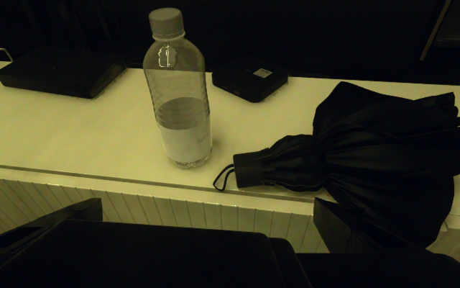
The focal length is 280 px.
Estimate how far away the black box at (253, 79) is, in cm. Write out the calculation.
True size ≈ 11.9 cm
Edges: (220, 68), (278, 88)
Apparent size = √((278 − 220)² + (88 − 68)²) = 61 px
Distance from the camera = focal length × true size / apparent size = 280 × 11.9 / 61 = 54.6 cm
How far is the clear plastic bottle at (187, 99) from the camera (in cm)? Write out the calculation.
True size ≈ 6.2 cm
Edges: (152, 103), (207, 97)
Apparent size = √((207 − 152)² + (103 − 97)²) = 55 px
Distance from the camera = focal length × true size / apparent size = 280 × 6.2 / 55 = 31.6 cm
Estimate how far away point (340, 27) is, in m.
0.52
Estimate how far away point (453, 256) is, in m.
0.34
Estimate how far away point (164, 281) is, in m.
0.02
